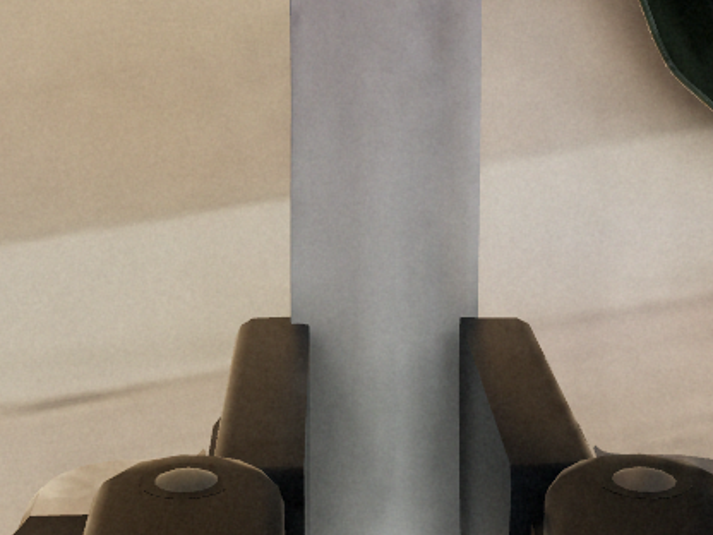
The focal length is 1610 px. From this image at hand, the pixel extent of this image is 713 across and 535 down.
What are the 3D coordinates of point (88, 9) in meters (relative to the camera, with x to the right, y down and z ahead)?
(-0.043, -0.042, 0.257)

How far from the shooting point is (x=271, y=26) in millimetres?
258

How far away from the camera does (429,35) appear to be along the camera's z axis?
0.133m

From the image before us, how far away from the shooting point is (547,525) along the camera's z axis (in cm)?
10.1

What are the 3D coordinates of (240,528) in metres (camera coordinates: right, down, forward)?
(-0.007, 0.015, 0.094)

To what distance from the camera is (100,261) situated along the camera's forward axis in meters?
0.264

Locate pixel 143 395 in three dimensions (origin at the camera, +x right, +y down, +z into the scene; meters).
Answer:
(-0.035, 0.021, 0.267)

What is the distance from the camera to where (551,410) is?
119 millimetres

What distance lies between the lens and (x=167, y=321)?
10.45 inches

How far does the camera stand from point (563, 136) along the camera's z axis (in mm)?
262

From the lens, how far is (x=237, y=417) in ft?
0.387

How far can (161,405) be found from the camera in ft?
0.878
